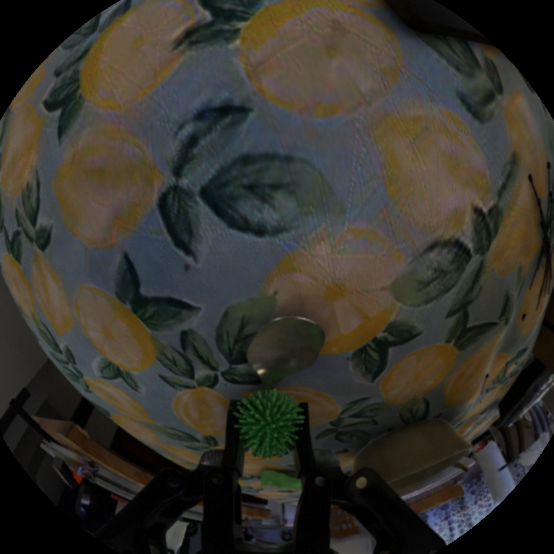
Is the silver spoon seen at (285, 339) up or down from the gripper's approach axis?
up
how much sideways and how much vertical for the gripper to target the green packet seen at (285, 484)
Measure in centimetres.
1.7 to the right, 26.6 down
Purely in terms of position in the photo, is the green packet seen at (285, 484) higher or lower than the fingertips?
lower
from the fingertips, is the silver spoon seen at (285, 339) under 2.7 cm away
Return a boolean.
false
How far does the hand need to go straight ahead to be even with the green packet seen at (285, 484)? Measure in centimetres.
1.6
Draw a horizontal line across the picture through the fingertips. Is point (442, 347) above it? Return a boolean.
true
